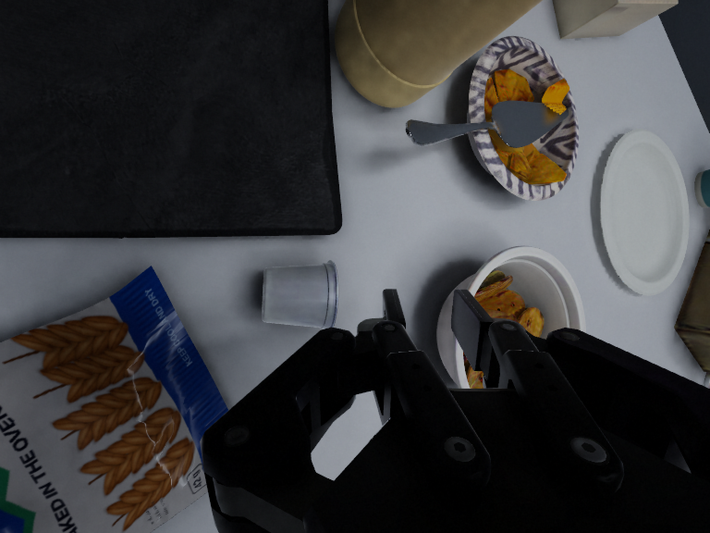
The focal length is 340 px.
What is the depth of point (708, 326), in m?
0.469
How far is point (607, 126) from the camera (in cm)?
43.5
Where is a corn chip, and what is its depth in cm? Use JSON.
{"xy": [540, 170], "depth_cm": 33.9}
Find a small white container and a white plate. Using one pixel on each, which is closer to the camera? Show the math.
Small white container: pixel (308, 306), depth ≈ 21.3 cm
White plate: pixel (630, 192), depth ≈ 45.2 cm
Comparison: 21.3 < 45.2
Closer to the camera: small white container
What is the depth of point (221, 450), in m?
0.071
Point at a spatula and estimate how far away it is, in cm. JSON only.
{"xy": [508, 126], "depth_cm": 30.9}
